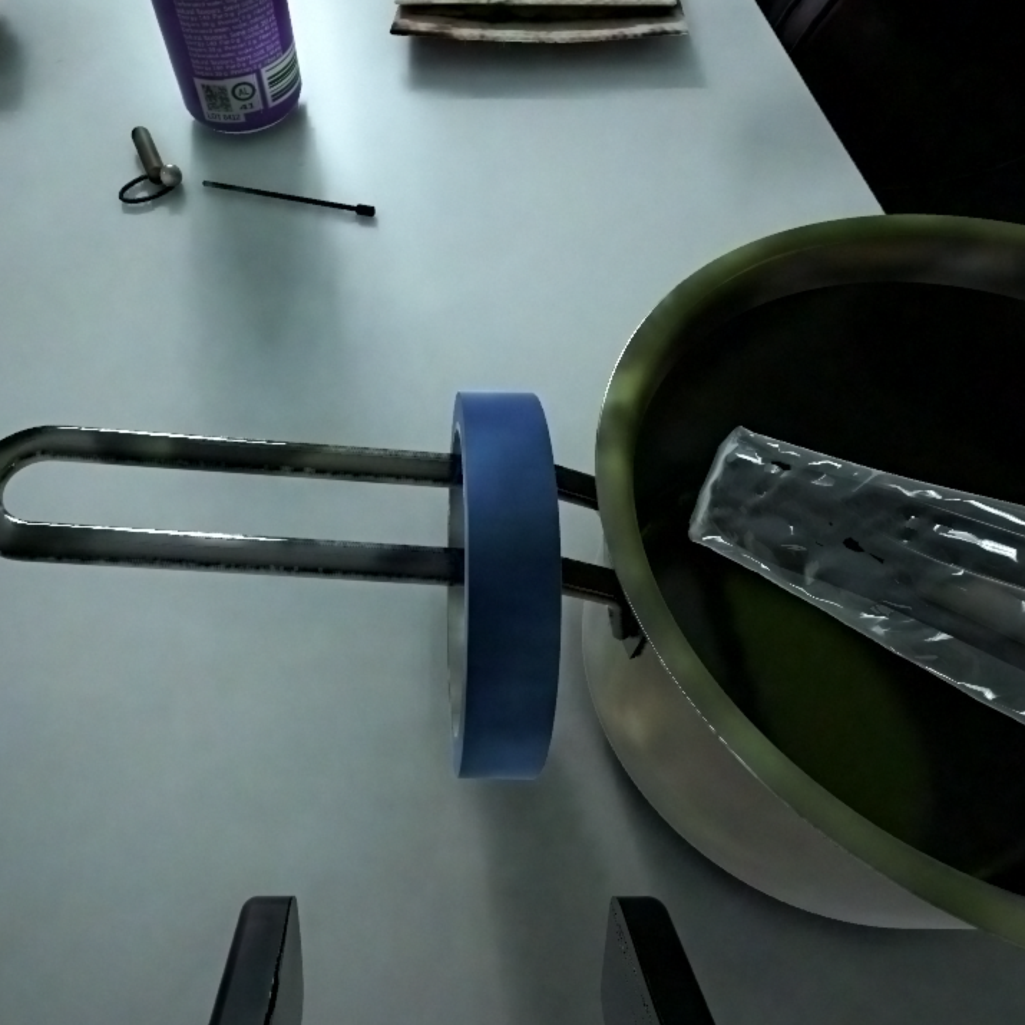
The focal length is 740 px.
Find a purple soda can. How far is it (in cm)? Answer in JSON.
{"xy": [235, 19], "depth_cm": 35.1}
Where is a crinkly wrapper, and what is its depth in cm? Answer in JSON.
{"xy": [922, 588], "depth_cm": 17.6}
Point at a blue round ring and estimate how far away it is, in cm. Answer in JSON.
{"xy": [486, 427], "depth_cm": 15.8}
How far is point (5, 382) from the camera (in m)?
0.32
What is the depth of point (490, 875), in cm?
21.4
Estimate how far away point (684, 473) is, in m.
0.27
